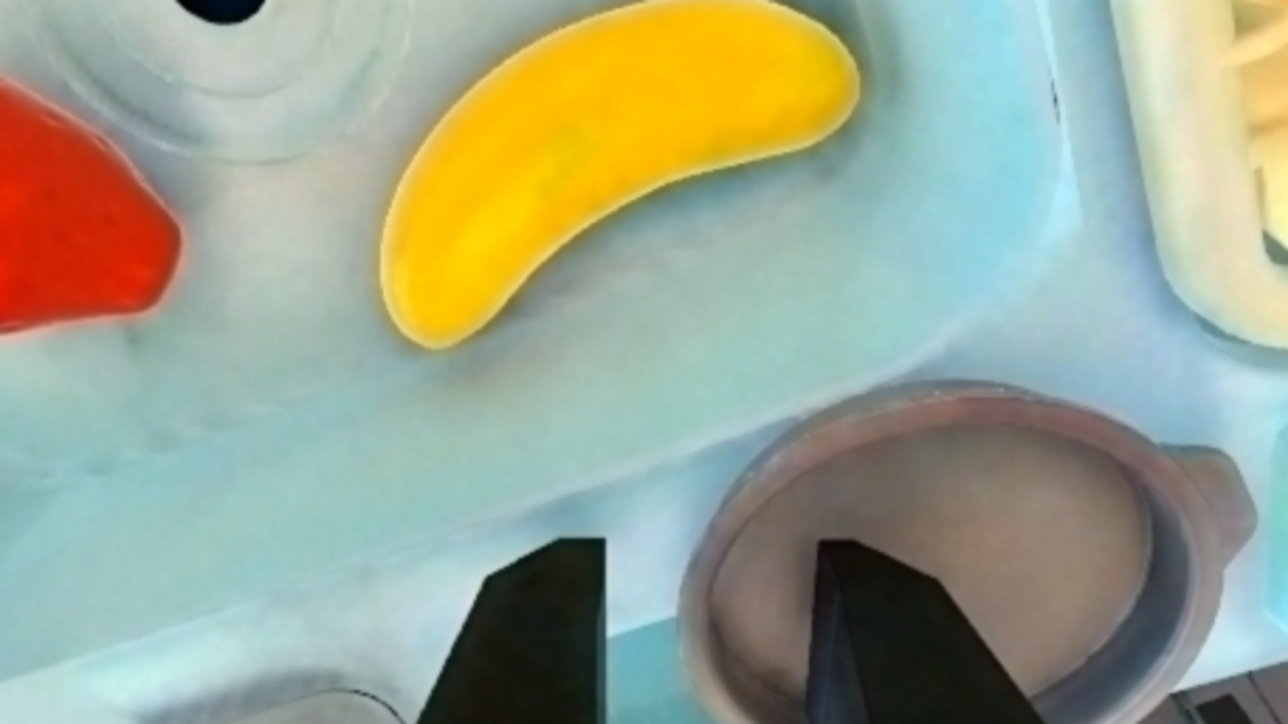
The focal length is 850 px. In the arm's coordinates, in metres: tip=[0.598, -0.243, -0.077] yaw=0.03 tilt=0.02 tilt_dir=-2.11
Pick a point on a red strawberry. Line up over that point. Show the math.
Red strawberry: pixel (15, 201)
Where the gripper would land: (706, 567)
Error right in the picture ≈ -0.099 m
Error up in the picture ≈ 0.040 m
Picture right, in the arm's axes = (cos(yaw), sin(yaw)) = (cos(0.03), sin(0.03)) = (1.000, 0.030)
Picture up, in the arm's axes = (-sin(yaw), cos(yaw)) = (-0.030, 1.000)
Move = error right × picture right + error up × picture up = -0.099 × (1.000, 0.030) + 0.040 × (-0.030, 1.000) = (-0.100, 0.037) m
Target = tip + move = (0.598, -0.243) + (-0.100, 0.037) = (0.498, -0.206) m
Distance to move = √((-0.100)² + 0.037²) = 0.107 m
Lined up before the move (within 0.02 m)? 0.107 ≥ 0.02, so no
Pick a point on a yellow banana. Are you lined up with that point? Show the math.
Yellow banana: pixel (584, 108)
Where the gripper would land: (706, 567)
Error right in the picture ≈ -0.017 m
Error up in the picture ≈ 0.053 m
Picture right, in the arm's axes = (cos(yaw), sin(yaw)) = (cos(0.03), sin(0.03)) = (1.000, 0.030)
Picture up, in the arm's axes = (-sin(yaw), cos(yaw)) = (-0.030, 1.000)
Move = error right × picture right + error up × picture up = -0.017 × (1.000, 0.030) + 0.053 × (-0.030, 1.000) = (-0.019, 0.052) m
Target = tip + move = (0.598, -0.243) + (-0.019, 0.052) = (0.579, -0.191) m
Distance to move = √((-0.019)² + 0.052²) = 0.055 m
Lined up (within 0.02 m)? 0.055 ≥ 0.02, so no
